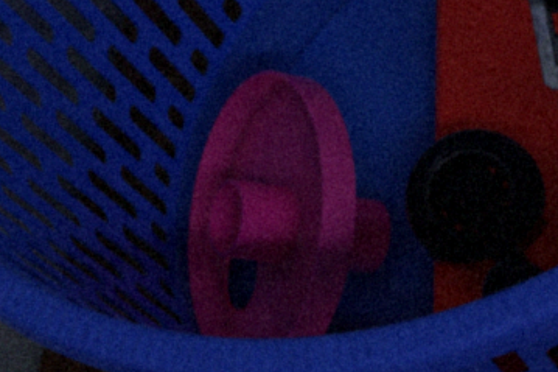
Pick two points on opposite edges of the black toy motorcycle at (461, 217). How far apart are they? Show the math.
Real span ≈ 6.2 cm
Opposite edges: (416, 237), (543, 183)
Span in pixels = √((543 − 416)² + (237 − 183)²) = 138 px
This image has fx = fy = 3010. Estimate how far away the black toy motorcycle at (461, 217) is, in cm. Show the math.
Distance = focal length × real span ÷ span in pixels = 3010 × 6.2 ÷ 138 = 135.2 cm
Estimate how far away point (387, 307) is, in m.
1.395
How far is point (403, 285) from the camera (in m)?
1.398
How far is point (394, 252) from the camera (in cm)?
141.0
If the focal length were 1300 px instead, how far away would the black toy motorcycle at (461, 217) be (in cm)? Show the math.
Distance = focal length × real span ÷ span in pixels = 1300 × 6.2 ÷ 138 = 58.4 cm
